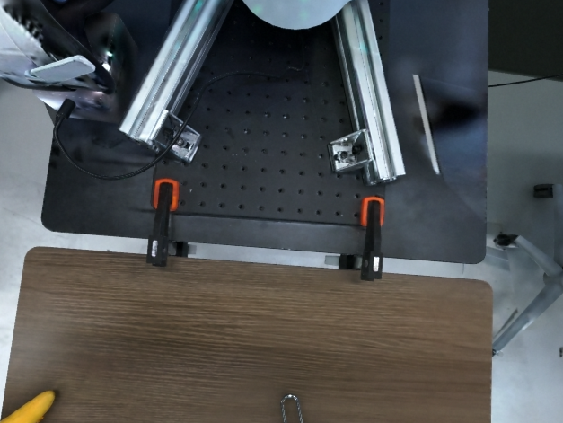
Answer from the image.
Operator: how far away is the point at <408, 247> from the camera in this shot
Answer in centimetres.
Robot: Close to 41 centimetres.
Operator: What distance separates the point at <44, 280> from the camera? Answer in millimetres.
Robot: Around 361 millimetres.
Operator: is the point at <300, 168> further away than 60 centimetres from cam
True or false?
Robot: False.
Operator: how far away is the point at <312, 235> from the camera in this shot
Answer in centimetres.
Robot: That's 40 centimetres.
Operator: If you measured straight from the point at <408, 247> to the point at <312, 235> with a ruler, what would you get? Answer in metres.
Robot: roughly 0.13 metres
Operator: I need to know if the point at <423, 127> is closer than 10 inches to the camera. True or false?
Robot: False.
